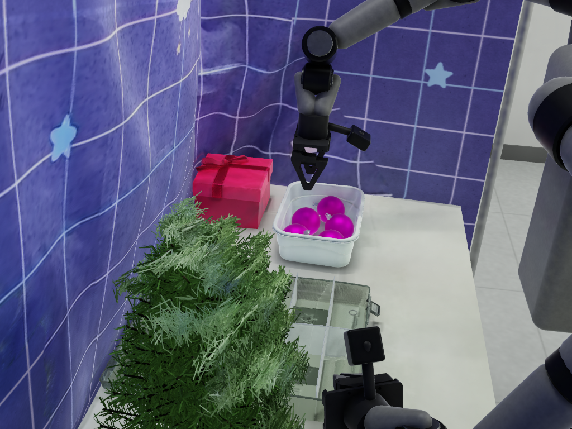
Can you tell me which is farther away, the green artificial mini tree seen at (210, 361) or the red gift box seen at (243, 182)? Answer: The red gift box
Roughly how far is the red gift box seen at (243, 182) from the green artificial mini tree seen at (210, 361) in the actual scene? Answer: 0.83 m
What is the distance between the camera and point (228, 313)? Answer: 0.65 m
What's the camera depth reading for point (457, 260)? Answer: 1.40 m
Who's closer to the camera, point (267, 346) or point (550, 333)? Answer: Point (267, 346)
